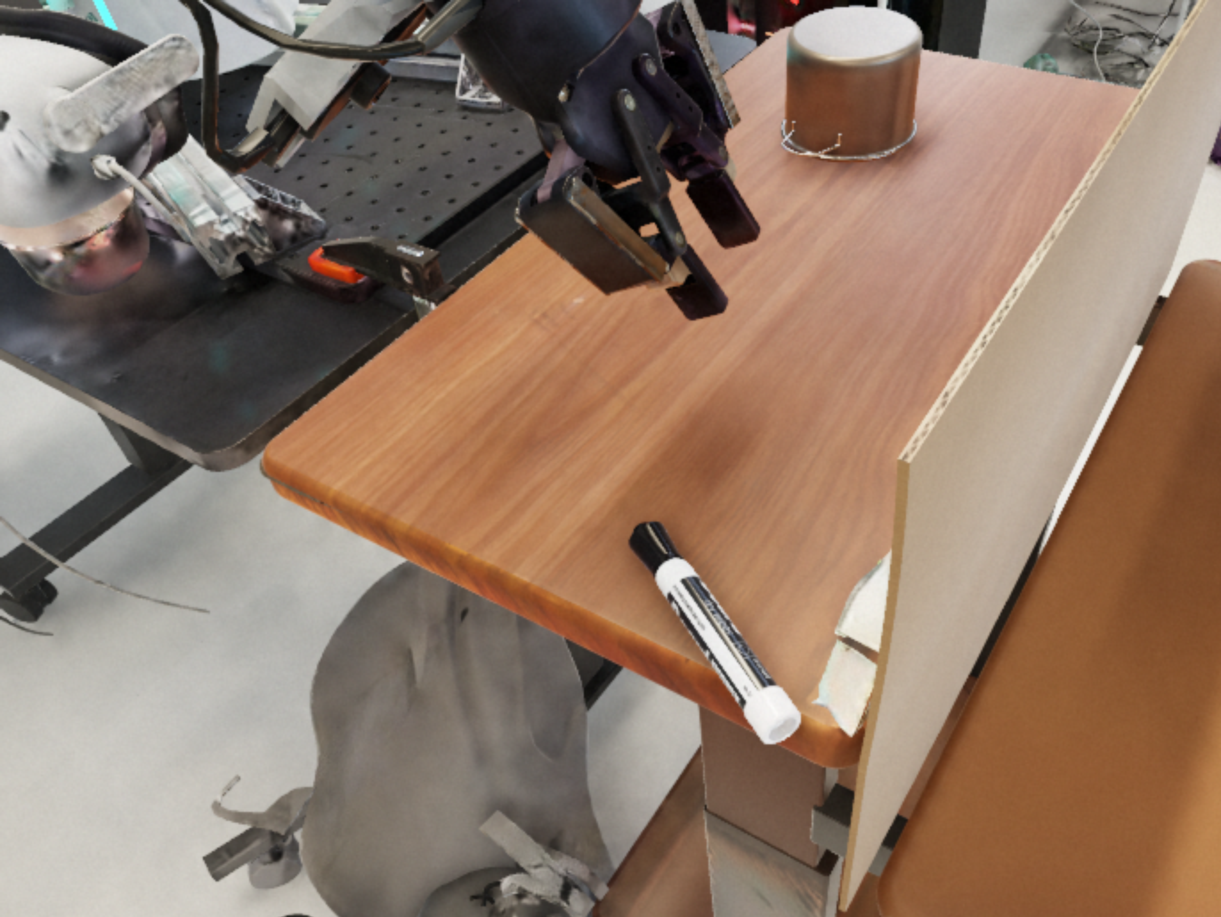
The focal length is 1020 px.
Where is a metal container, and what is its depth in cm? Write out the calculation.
Position in the image: (833, 59)
Endpoints: (847, 161), (856, 7)
Apparent size = √((856 - 847)² + (161 - 7)²) = 154 px
Real size ≈ 10.8 cm
Distance from the camera = focal length · real size / apparent size = 1020 · 10.8 / 154 = 71.5 cm
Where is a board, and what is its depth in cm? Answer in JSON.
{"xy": [1013, 422], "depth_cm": 37.3}
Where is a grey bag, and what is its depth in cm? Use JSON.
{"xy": [479, 825], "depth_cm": 97.2}
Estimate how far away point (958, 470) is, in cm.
31.7
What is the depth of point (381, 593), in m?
1.002
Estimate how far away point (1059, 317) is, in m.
0.380
